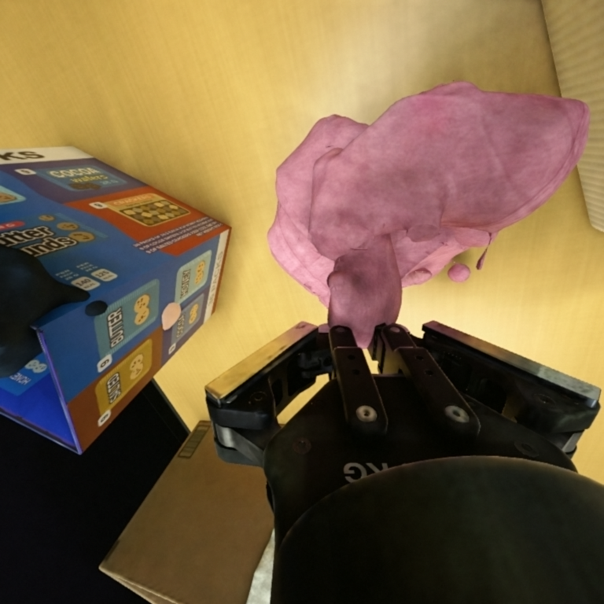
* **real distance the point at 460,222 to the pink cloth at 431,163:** 3.9 cm
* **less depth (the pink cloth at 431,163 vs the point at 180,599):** the pink cloth at 431,163
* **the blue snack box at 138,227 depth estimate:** 25.1 cm
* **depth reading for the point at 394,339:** 11.9 cm
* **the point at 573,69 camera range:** 17.4 cm
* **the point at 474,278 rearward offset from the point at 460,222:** 15.0 cm
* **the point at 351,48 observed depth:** 21.5 cm
